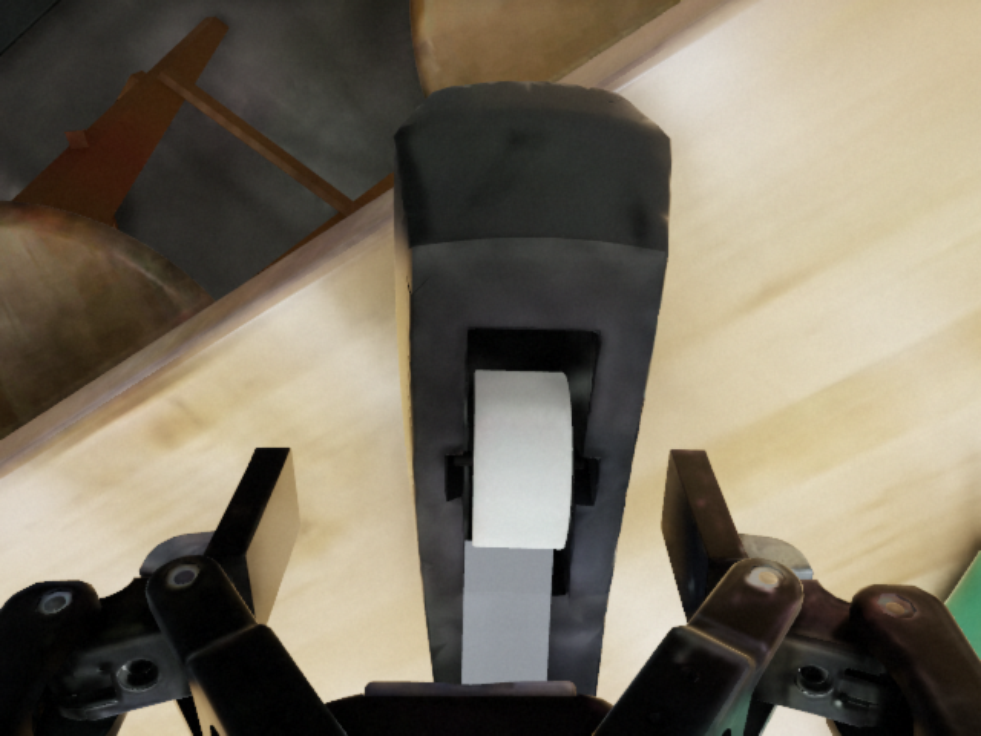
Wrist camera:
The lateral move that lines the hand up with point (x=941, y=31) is 10.1 centimeters right.
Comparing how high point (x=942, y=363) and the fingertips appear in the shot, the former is higher.
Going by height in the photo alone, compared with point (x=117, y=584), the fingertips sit higher.
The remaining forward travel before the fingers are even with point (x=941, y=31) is 3.3 centimeters.
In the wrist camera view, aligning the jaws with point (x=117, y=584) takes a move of 11.3 centimeters left and 7.0 centimeters down.
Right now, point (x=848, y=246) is 10.5 centimeters from the gripper tips.
